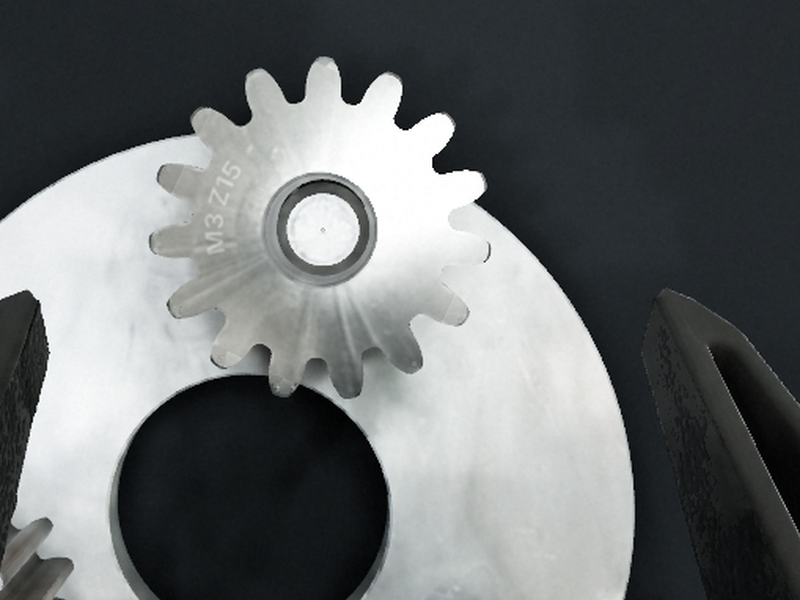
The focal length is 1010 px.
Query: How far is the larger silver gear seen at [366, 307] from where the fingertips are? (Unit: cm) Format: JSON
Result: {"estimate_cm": 2.6}
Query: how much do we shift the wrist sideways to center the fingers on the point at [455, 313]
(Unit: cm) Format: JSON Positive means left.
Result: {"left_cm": -1.6}
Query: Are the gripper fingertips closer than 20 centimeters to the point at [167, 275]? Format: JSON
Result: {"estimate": true}
